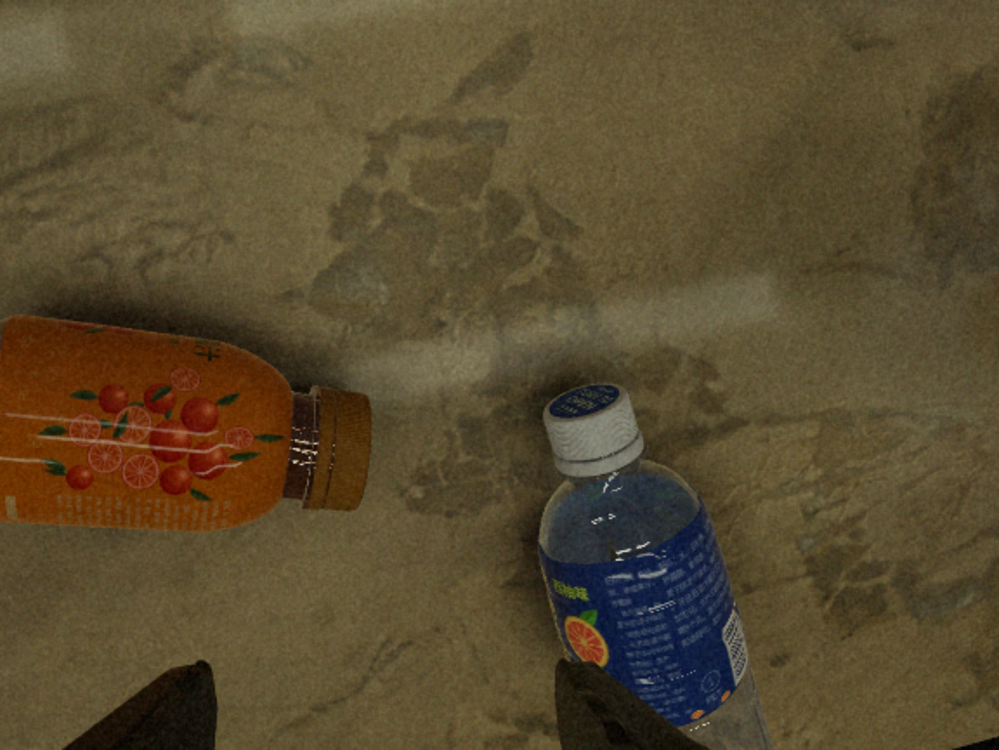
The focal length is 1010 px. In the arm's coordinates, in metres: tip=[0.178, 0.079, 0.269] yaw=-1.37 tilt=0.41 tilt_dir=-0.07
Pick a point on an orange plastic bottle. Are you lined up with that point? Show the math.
Orange plastic bottle: at (106, 407)
Going straight down, the gripper lands at: (312, 307)
Gap right in the image ≈ -0.062 m
Gap up in the image ≈ -0.012 m
Image right, in the arm's axes = (cos(yaw), sin(yaw)) = (cos(-1.37), sin(-1.37)) = (0.199, -0.980)
Image up, in the arm's axes = (-sin(yaw), cos(yaw)) = (0.980, 0.199)
Move = gap right * image right + gap up * image up = -0.062 * (0.199, -0.980) + (-0.012) * (0.980, 0.199) = (-0.024, 0.058) m
Target = tip + move = (0.178, 0.079) + (-0.024, 0.058) = (0.154, 0.137) m
Distance to move = sqrt((-0.024)^2 + 0.058^2) = 0.063 m
Lined up (within 0.02 m)? 0.063 >= 0.02, so no
